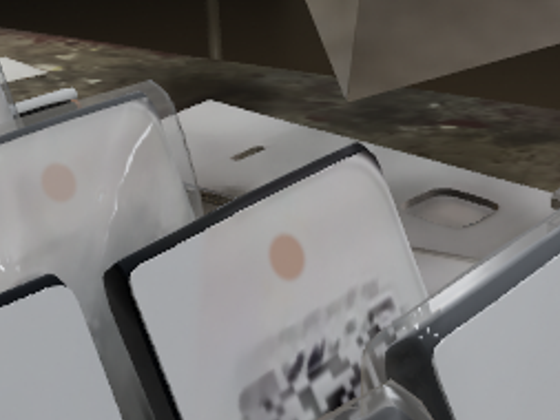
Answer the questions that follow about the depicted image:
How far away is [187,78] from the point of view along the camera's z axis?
0.944 meters

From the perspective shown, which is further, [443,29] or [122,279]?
[443,29]

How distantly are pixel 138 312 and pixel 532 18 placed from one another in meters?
0.261

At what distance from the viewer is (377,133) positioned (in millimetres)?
773

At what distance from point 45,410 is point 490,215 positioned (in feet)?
1.202

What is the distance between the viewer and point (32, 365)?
22.7 cm

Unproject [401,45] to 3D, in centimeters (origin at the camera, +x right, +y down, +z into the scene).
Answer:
(4.5, -6.1, 44.3)

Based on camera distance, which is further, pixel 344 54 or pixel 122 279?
pixel 344 54

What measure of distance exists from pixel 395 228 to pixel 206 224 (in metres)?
0.065

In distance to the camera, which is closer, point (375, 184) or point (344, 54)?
point (375, 184)

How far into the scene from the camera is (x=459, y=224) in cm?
56.1

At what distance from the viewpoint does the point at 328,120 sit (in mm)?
809

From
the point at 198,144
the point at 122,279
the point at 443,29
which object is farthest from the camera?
the point at 198,144

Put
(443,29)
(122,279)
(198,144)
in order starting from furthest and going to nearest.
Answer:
(198,144) > (443,29) > (122,279)

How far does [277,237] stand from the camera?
27.4 centimetres

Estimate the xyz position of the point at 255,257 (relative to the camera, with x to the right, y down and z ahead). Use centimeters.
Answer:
(-0.6, 1.1, 26.8)

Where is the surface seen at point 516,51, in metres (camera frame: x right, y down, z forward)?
(0.092, -0.062, 0.469)

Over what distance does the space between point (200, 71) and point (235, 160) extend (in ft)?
1.109

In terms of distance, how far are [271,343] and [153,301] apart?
0.110 ft

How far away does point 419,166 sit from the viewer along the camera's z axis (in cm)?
62.0

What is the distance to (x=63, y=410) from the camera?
230mm

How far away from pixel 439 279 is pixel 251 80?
470mm

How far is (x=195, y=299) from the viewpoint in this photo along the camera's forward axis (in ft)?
0.830
